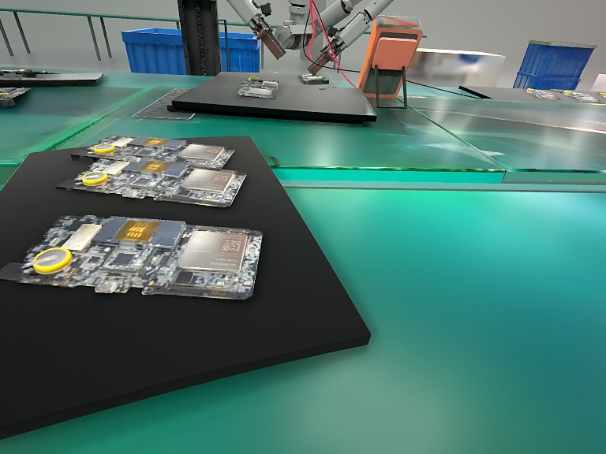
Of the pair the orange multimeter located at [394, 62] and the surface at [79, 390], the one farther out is the orange multimeter located at [394, 62].
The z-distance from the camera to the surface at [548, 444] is 17 centimetres.
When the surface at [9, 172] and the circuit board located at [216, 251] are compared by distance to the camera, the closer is the circuit board located at [216, 251].
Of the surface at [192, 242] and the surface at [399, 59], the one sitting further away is the surface at [399, 59].
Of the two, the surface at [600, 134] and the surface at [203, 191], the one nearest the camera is the surface at [203, 191].
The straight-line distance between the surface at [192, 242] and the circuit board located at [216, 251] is 2 centimetres.
